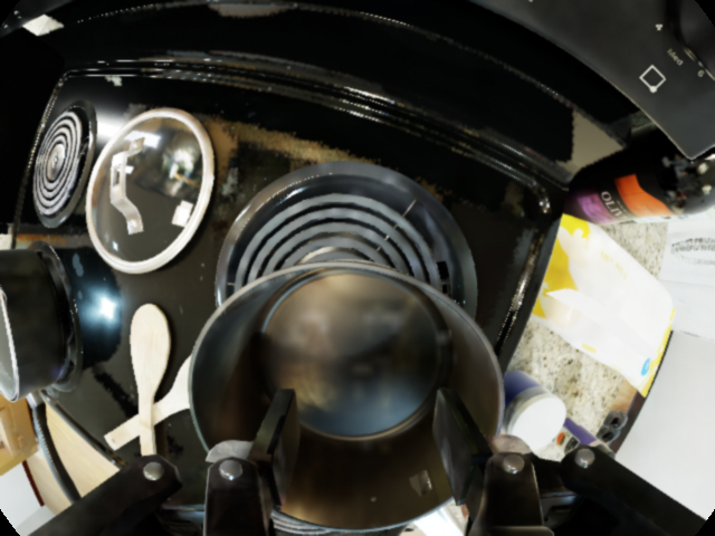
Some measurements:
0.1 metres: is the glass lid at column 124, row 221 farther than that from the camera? Yes
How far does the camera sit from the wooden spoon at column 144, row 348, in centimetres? ~24.8 centimetres
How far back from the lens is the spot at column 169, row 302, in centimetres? ~25.6 centimetres
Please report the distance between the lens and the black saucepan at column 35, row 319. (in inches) ~7.8 inches
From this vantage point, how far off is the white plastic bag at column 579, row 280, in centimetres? ~24.6 centimetres
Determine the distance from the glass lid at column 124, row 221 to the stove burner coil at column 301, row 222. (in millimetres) ~186 millimetres
